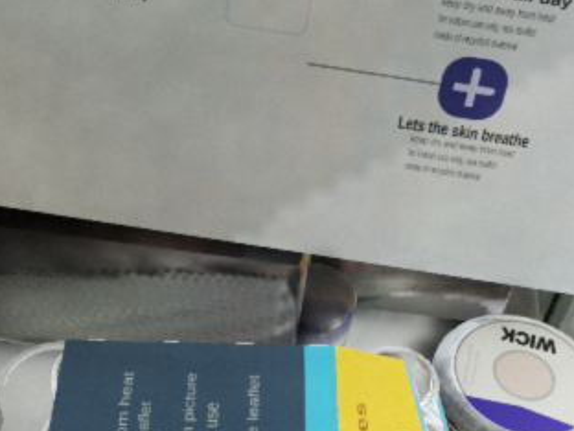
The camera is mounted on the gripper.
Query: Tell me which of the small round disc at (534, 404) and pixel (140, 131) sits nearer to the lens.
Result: pixel (140, 131)
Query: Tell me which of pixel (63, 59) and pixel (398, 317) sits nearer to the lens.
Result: pixel (63, 59)
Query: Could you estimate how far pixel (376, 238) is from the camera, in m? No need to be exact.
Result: 0.19
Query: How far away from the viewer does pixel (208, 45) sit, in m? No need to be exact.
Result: 0.17
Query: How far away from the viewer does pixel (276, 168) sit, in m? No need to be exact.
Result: 0.18
